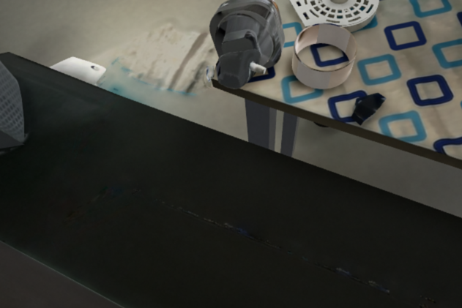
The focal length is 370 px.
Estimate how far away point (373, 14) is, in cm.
51.9
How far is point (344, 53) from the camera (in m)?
0.514
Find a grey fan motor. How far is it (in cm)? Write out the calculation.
Pixel: (239, 34)
Edges: (215, 47), (284, 36)
Span in pixels = √((284 - 215)² + (47 - 36)²) = 70 px
True span ≈ 9.1 cm
Distance from the camera = focal length · true span / span in pixels = 370 · 9.1 / 70 = 48.1 cm
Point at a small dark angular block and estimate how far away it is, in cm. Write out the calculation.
Pixel: (363, 112)
Edges: (354, 119), (376, 93)
Span in pixels = √((376 - 354)² + (119 - 93)²) = 34 px
True span ≈ 4.5 cm
Distance from the camera = focal length · true span / span in pixels = 370 · 4.5 / 34 = 49.0 cm
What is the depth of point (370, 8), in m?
0.541
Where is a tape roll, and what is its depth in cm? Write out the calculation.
Pixel: (347, 41)
Edges: (321, 89), (327, 23)
Span in pixels = √((327 - 321)² + (89 - 23)²) = 66 px
True span ≈ 8.8 cm
Distance from the camera = focal length · true span / span in pixels = 370 · 8.8 / 66 = 49.3 cm
